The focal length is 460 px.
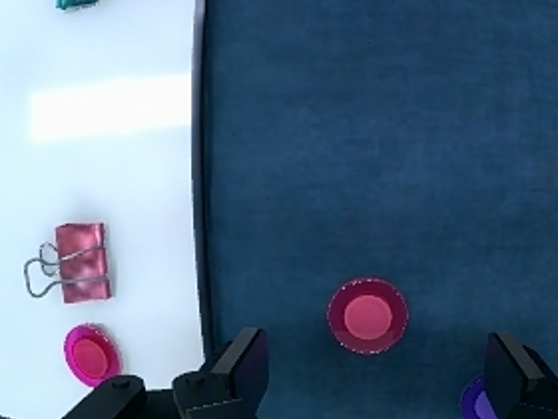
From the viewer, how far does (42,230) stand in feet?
0.625

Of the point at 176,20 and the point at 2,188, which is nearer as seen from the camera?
the point at 176,20

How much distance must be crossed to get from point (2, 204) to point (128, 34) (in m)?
0.099

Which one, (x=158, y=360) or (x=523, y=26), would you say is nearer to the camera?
(x=523, y=26)

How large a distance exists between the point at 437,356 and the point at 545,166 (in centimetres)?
8.8

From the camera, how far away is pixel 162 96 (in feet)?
0.566

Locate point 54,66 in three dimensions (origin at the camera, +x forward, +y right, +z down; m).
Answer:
(0.181, -0.101, -0.063)

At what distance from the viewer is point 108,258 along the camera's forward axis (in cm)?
18.5

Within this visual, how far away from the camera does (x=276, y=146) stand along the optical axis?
0.172 m

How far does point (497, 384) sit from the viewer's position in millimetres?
118

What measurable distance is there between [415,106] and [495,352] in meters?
0.092

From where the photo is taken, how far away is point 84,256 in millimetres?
178

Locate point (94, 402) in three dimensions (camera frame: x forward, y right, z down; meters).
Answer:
(0.094, -0.045, 0.043)

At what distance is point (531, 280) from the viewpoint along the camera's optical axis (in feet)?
0.519

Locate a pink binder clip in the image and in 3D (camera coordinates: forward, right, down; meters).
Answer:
(74,240), at (0.176, -0.085, 0.011)

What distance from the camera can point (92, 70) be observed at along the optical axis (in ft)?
0.583

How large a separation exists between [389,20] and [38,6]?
0.517ft

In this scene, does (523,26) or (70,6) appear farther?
(70,6)
